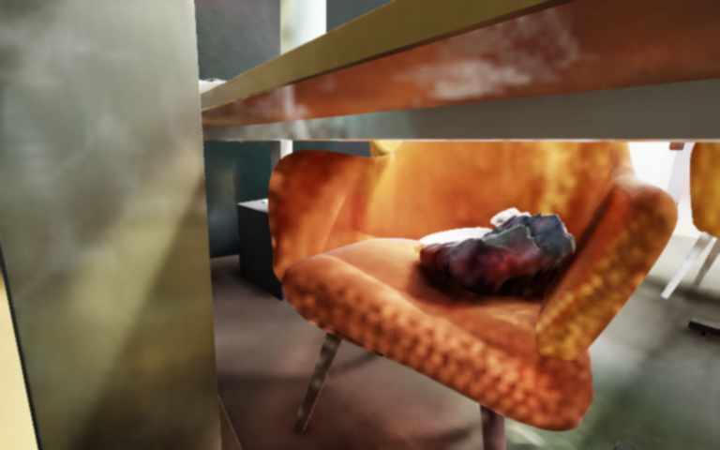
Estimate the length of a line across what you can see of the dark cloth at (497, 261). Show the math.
True size ≈ 12.5 cm
Edge pixels: (497, 226), (497, 295)
Size in pixels = 295 − 226 = 69 px
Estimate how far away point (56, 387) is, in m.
0.327
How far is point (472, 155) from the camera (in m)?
0.926
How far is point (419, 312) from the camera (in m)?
0.499
